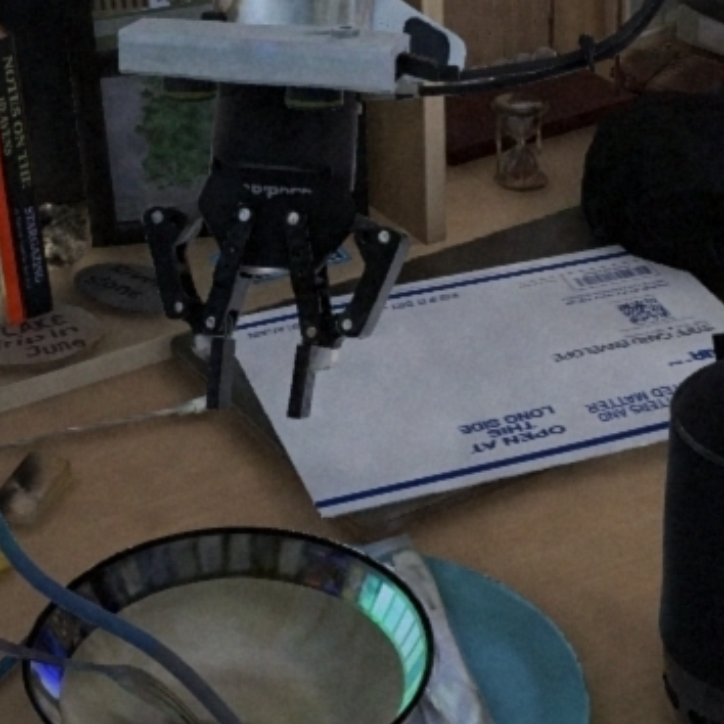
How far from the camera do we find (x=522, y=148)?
145.3 cm

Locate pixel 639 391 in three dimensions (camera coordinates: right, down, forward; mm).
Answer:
(170, 18, 1216)

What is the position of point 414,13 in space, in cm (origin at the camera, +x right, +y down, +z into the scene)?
(2.6, -17.7, 101.3)

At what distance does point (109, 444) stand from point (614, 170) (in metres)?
0.411

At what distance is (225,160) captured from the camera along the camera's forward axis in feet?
3.268

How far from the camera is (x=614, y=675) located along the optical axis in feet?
3.352

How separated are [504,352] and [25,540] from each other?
32.9 cm

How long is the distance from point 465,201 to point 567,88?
19.1 centimetres

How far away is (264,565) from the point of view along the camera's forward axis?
40.37 inches

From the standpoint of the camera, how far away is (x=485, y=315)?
1.308m

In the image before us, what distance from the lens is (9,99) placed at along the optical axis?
49.40 inches

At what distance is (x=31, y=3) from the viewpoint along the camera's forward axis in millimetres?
1399

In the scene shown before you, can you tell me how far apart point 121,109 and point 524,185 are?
30.6cm

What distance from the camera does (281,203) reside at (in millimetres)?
1003

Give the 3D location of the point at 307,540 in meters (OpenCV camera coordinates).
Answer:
(-0.028, 0.093, 1.021)

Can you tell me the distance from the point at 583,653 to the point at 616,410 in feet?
0.684

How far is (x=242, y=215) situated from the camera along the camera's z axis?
1.001 meters

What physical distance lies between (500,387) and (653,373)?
0.316ft
